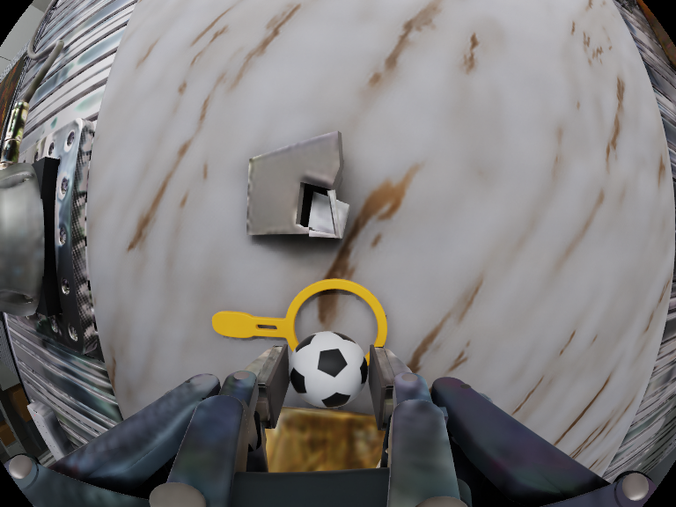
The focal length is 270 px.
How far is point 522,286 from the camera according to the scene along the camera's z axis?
15.1 cm

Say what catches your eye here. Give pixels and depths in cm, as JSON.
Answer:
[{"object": "small grey bracket", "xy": [275, 175], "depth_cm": 14.0}, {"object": "yellow bubble ring", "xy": [227, 319], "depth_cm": 16.0}]

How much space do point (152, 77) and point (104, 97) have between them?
0.068 metres

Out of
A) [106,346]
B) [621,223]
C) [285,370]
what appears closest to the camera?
[285,370]

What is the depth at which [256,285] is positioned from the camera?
0.162 m

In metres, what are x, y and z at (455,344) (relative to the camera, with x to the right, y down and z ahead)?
(0.075, 0.058, 0.157)

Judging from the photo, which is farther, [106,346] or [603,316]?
[106,346]

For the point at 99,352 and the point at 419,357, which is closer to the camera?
the point at 419,357

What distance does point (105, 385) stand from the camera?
183mm

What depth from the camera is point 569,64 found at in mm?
133

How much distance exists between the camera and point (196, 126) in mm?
156

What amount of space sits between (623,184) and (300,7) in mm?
303

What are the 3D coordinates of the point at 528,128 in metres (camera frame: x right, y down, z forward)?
(0.132, -0.087, 0.142)

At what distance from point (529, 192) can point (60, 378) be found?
52.9 centimetres

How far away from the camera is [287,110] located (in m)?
0.152

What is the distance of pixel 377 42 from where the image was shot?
14.5cm

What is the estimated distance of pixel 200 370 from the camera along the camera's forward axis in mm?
170

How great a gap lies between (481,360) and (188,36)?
33.4 cm
